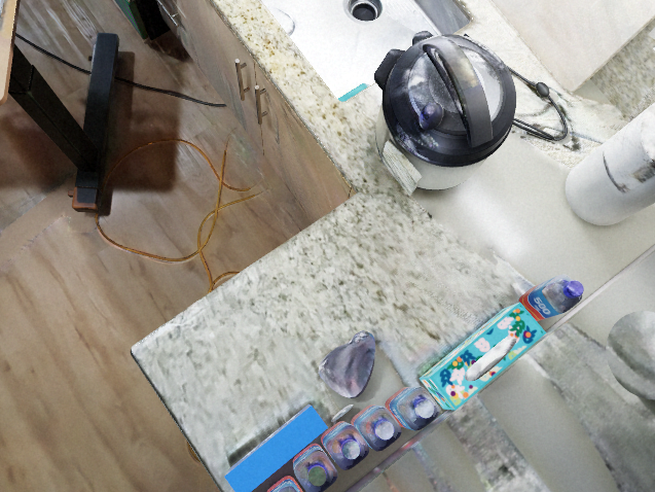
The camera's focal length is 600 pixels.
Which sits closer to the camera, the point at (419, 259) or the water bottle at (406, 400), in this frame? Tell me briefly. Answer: Looks like the water bottle at (406, 400).
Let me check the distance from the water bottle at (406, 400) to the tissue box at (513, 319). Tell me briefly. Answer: Around 27.5 cm.
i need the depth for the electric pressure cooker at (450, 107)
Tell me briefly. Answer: The depth is 107.6 cm.
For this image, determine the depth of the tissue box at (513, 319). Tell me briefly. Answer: Approximately 114.9 cm.
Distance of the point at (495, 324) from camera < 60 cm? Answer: Nope
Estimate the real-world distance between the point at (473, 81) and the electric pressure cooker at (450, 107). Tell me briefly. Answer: My estimate is 6.0 cm.
